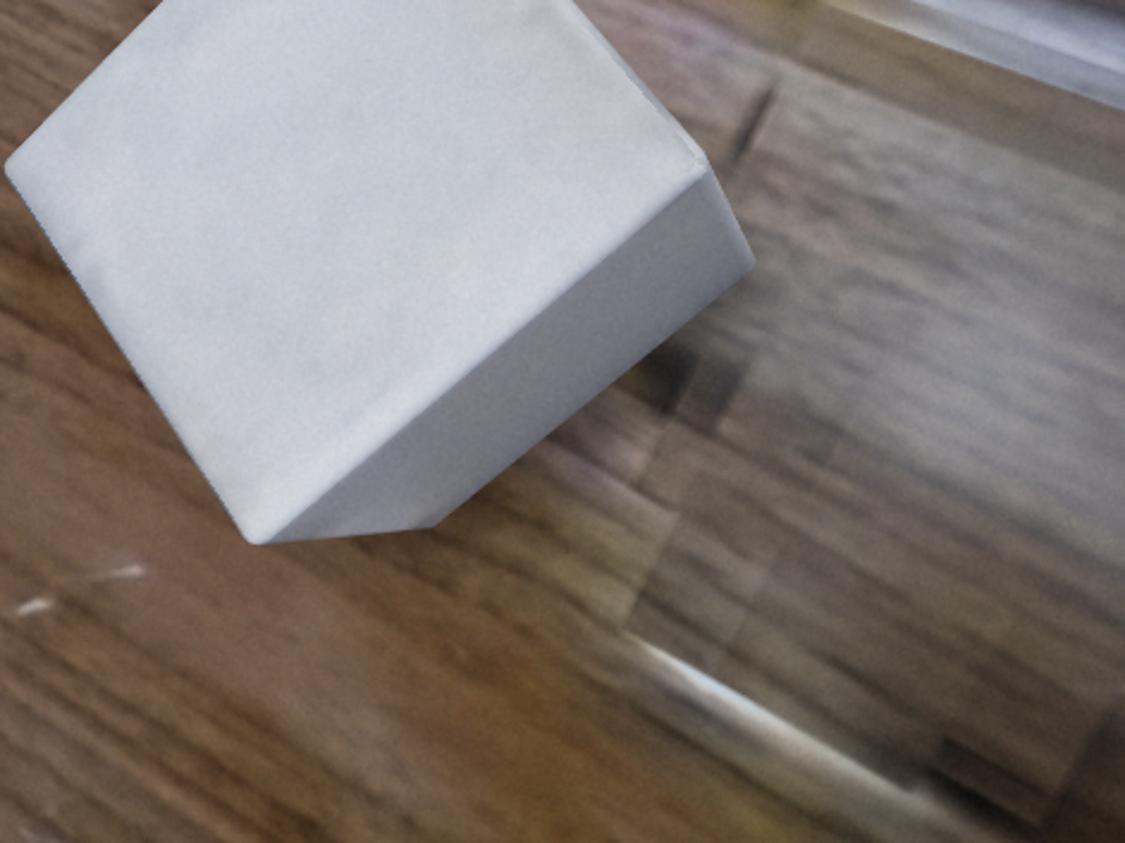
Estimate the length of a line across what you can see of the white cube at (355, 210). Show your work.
Actual size: about 5.4 cm
Opposite edges: (141, 384), (590, 21)
Size in the image = sqrt((590 - 141)^2 + (384 - 21)^2) = 577 px
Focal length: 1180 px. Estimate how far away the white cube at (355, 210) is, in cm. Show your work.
Depth = focal length * actual size / size in the image = 1180 * 5.4 / 577 = 11.0 cm
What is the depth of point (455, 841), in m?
0.15
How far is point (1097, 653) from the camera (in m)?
0.13
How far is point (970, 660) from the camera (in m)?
0.14
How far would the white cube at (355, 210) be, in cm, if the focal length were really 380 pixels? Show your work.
Depth = focal length * actual size / size in the image = 380 * 5.4 / 577 = 3.6 cm
